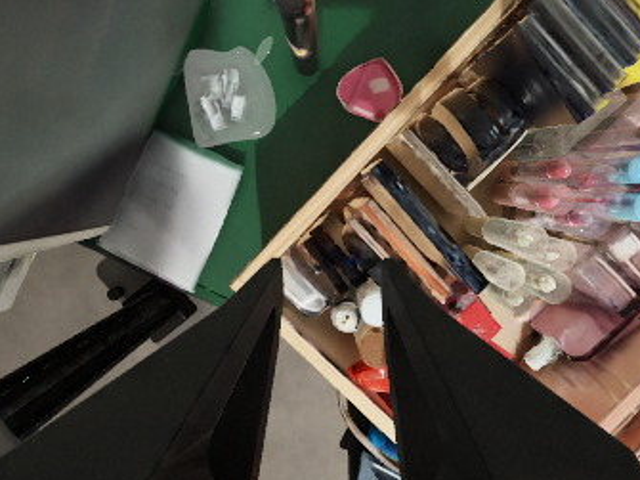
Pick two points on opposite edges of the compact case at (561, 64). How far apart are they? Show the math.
Real size: about 5.6 cm
Endpoints: (521, 19), (601, 108)
Size in the image = sqrt((601 - 521)^2 + (108 - 19)^2) = 120 px
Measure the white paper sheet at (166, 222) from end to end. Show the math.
Real size: about 10.3 cm
Endpoints: (145, 265), (204, 147)
Size in the image = sqrt((204 - 145)^2 + (265 - 147)^2) = 132 px
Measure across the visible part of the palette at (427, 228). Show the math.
Real size: about 8.9 cm
Endpoints: (371, 164), (481, 290)
Size in the image = sqrt((481 - 371)^2 + (290 - 164)^2) = 167 px
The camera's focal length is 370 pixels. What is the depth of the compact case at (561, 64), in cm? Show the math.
Distance from the camera = focal length * real size / size in the image = 370 * 5.6 / 120 = 17.3 cm
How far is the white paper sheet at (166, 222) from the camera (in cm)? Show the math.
Distance from the camera = focal length * real size / size in the image = 370 * 10.3 / 132 = 28.9 cm
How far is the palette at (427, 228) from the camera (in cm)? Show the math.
Distance from the camera = focal length * real size / size in the image = 370 * 8.9 / 167 = 19.7 cm
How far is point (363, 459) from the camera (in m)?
0.80
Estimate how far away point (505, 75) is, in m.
0.22
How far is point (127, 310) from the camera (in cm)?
90.5
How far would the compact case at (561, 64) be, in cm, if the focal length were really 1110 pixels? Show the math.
Distance from the camera = focal length * real size / size in the image = 1110 * 5.6 / 120 = 51.8 cm
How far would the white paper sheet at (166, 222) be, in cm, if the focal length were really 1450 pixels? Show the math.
Distance from the camera = focal length * real size / size in the image = 1450 * 10.3 / 132 = 113.1 cm
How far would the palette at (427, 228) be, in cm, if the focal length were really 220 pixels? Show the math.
Distance from the camera = focal length * real size / size in the image = 220 * 8.9 / 167 = 11.7 cm
